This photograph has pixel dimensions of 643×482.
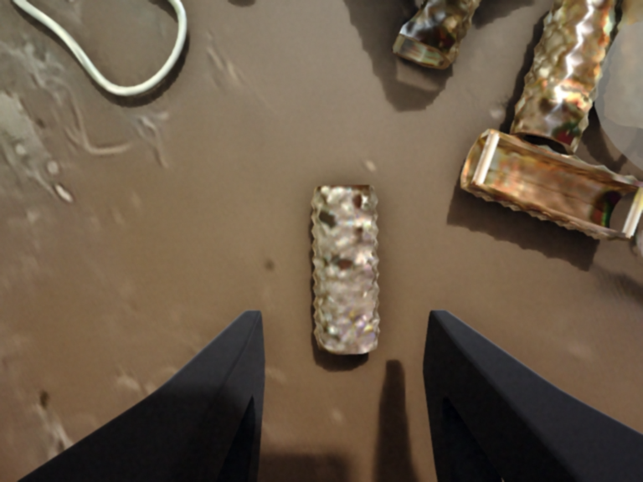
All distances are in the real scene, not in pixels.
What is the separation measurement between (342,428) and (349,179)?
0.057 metres

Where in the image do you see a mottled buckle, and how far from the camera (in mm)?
(336, 302), 107 mm

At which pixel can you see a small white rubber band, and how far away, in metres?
(156, 77), 0.115 metres

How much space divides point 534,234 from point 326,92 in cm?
5.8

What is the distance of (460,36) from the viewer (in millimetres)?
107

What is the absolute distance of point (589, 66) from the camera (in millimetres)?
102

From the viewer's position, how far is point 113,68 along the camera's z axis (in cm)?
11.9

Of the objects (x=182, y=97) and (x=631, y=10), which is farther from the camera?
(x=182, y=97)

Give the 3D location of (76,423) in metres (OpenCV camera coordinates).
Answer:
(-0.056, 0.042, 0.121)

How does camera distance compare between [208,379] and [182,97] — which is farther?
[182,97]

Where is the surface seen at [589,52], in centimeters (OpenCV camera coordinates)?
(5.2, -3.7, 10.2)

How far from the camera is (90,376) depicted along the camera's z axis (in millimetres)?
121

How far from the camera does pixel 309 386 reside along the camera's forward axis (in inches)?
4.80

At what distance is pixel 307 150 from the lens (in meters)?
0.120

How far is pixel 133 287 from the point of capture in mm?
121

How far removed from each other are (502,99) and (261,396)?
0.274 ft

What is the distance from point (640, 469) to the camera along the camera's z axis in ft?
0.141

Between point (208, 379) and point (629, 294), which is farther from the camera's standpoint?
point (629, 294)

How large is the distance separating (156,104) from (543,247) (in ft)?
0.309
